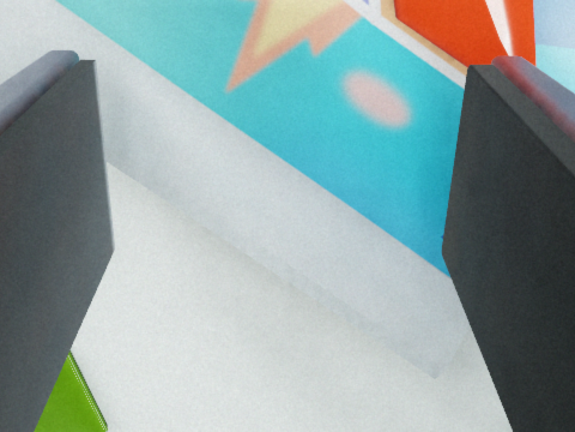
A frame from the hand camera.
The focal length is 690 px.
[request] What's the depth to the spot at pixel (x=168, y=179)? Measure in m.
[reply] about 0.115 meters
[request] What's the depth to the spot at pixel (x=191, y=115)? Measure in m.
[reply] about 0.116 meters
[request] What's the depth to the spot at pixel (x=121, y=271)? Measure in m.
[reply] about 0.160 meters
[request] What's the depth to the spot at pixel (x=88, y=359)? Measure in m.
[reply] about 0.172 meters
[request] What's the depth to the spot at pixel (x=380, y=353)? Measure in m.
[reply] about 0.172 meters
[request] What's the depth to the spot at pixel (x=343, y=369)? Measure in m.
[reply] about 0.174 meters
